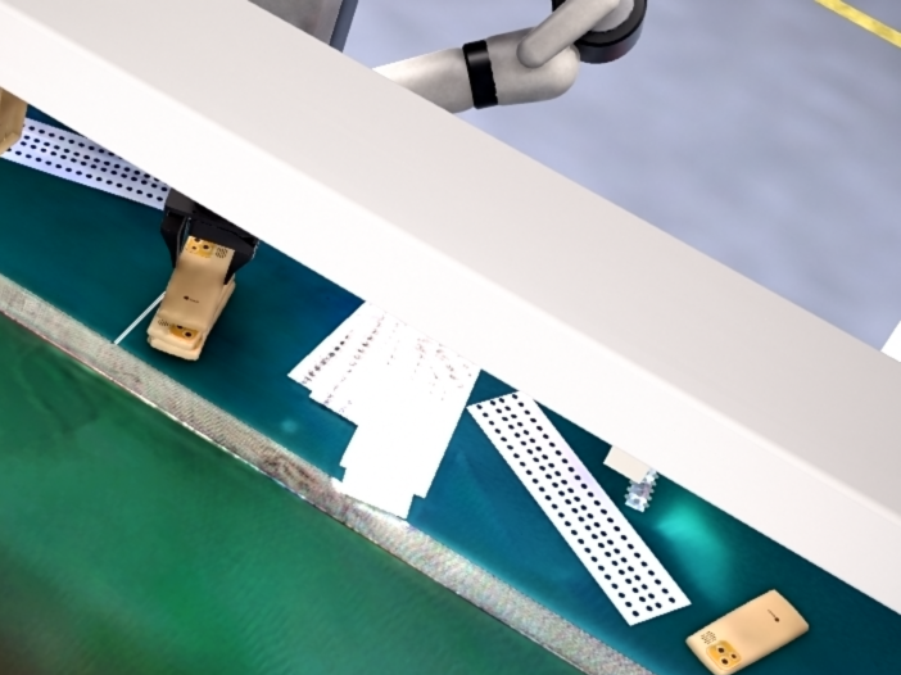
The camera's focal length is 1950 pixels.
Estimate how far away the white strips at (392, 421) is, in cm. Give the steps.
Physical size ≈ 6.4 cm
Endpoints: (371, 414), (429, 433)
Apparent size = √((429 − 371)² + (433 − 414)²) = 61 px
Depth = focal length × physical size / apparent size = 1950 × 6.4 / 61 = 204.6 cm
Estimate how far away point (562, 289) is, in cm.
71.4
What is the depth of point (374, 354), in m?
2.086
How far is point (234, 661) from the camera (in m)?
1.795
